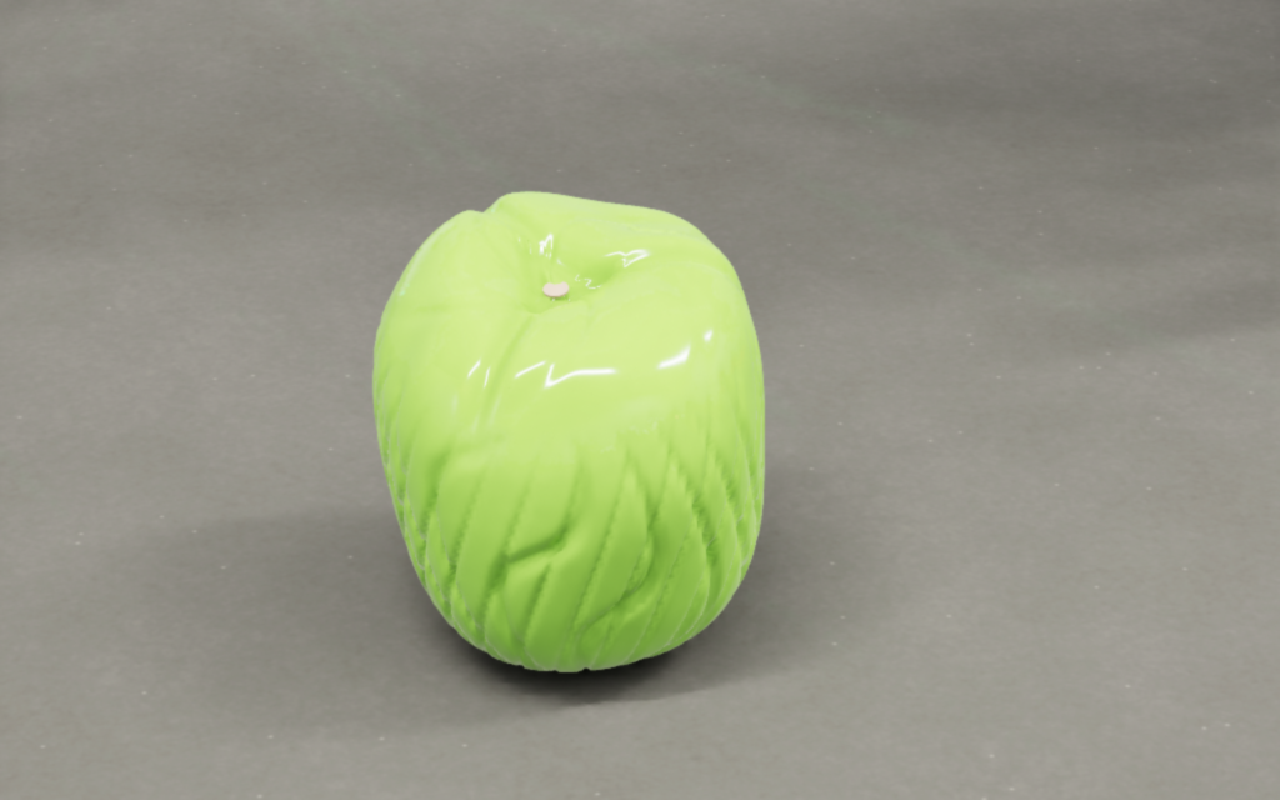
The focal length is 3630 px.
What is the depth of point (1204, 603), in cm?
65.5
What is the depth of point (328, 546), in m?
0.670
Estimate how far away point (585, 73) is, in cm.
86.0
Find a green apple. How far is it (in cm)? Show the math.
Pixel: (596, 550)
Edge pixels: (568, 196), (568, 672)
Span in pixels = 672 - 196 = 476 px
Real span ≈ 8.1 cm
Distance from the camera = focal length · real span / span in pixels = 3630 · 8.1 / 476 = 61.8 cm
